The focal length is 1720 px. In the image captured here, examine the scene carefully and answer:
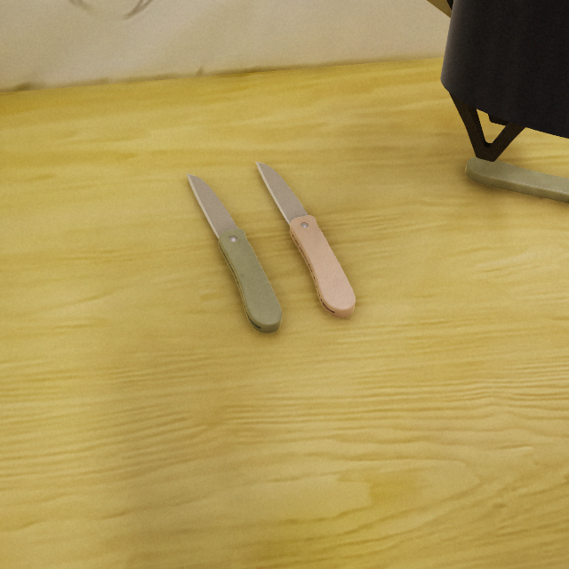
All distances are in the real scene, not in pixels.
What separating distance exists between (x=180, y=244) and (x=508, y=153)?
285 mm

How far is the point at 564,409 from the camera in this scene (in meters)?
1.15

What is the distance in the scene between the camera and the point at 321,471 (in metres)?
1.10

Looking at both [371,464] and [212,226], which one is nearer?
[371,464]

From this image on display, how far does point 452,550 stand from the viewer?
3.473ft

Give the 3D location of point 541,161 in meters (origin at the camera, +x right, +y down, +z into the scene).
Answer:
(0.202, -0.097, 1.348)

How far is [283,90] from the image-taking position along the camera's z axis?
4.559 ft

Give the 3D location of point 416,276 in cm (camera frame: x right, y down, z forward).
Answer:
(9.5, -0.5, 123.9)

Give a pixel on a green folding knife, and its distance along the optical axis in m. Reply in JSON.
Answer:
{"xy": [544, 183], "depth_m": 1.311}

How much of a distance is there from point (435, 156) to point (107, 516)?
43.7 centimetres

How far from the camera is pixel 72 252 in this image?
123.0 centimetres

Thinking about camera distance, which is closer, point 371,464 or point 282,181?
point 371,464

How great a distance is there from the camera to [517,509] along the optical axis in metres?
1.09

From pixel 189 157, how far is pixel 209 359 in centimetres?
21.6

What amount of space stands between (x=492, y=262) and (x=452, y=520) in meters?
0.25

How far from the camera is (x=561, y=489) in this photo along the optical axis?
1.10 meters

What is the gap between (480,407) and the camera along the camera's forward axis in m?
1.15

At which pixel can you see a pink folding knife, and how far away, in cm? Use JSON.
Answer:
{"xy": [340, 297], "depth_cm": 120.1}

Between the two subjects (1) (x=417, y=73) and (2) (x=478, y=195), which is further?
(1) (x=417, y=73)
